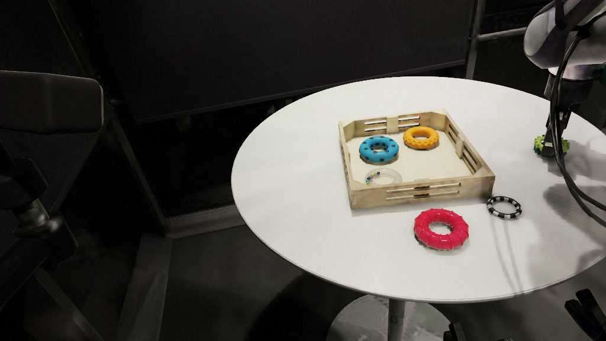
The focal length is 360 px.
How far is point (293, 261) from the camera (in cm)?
65.3
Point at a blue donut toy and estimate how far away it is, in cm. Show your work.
Position in the image: (394, 147)
Opposite edges: (358, 149), (398, 149)
Size in the image = 398 − 358 = 40 px
Physical size ≈ 9.7 cm
Distance = focal length × physical size ÷ size in the image = 360 × 9.7 ÷ 40 = 87.3 cm
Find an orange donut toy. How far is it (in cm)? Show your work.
Position in the image: (407, 140)
Opposite edges: (403, 137), (438, 137)
Size in the image = 438 − 403 = 35 px
Physical size ≈ 8.6 cm
Distance = focal length × physical size ÷ size in the image = 360 × 8.6 ÷ 35 = 88.5 cm
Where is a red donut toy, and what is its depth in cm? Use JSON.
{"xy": [453, 221], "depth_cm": 65.4}
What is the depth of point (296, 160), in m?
0.926
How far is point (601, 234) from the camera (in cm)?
61.5
